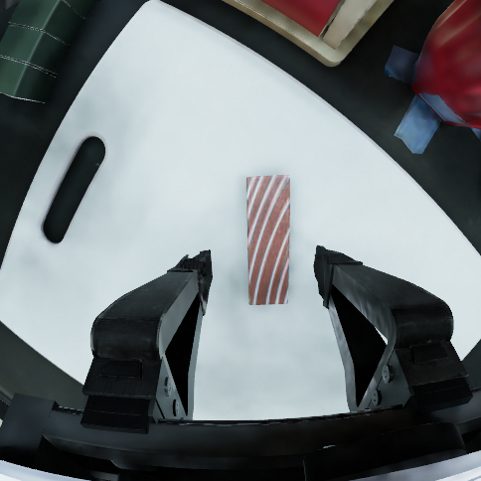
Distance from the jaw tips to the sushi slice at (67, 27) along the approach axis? 8.1 cm
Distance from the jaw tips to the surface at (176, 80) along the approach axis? 7.2 cm
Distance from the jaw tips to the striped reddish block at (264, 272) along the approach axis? 2.0 cm
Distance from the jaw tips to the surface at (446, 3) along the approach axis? 10.5 cm
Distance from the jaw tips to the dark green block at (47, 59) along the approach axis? 6.9 cm
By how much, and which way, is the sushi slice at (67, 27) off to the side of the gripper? left: 12.1 cm
